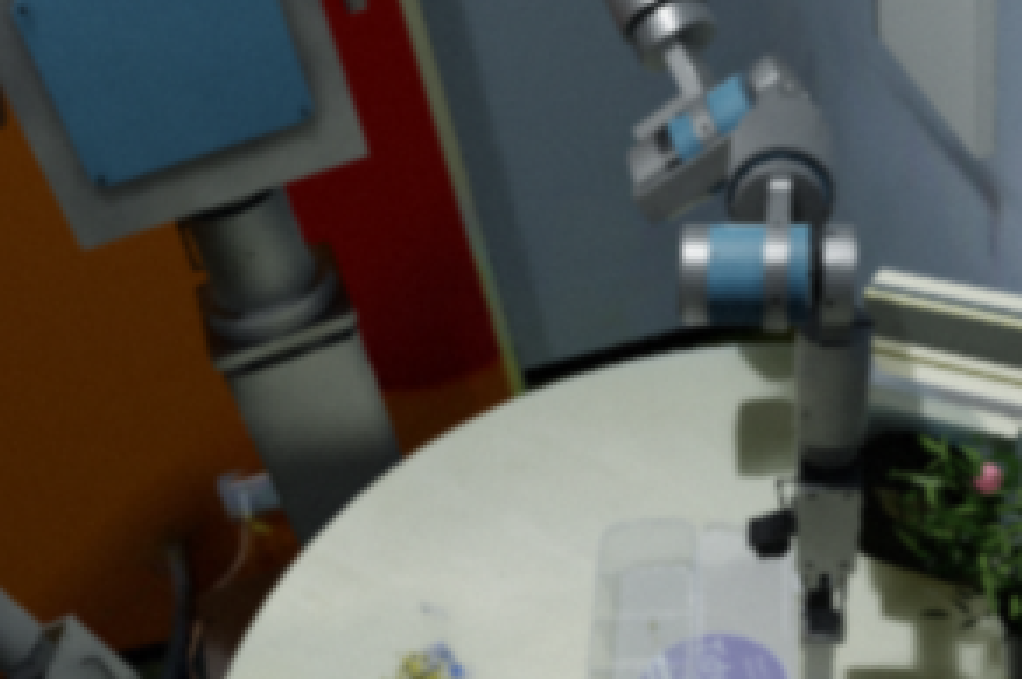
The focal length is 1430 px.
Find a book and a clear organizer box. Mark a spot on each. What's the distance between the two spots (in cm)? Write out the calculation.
Book: pixel (971, 337), depth: about 110.7 cm
Clear organizer box: pixel (726, 645), depth: about 118.0 cm
Gap in the image plane: about 30.4 cm
Depth gap = 118.0 - 110.7 = 7.3 cm
Straight-line distance = sqrt(gap in the image plane^2 + depth gap^2) = sqrt(30.4^2 + 7.3^2) = 31.3 cm
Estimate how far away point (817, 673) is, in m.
1.083
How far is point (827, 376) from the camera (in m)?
0.882
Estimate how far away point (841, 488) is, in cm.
92.6
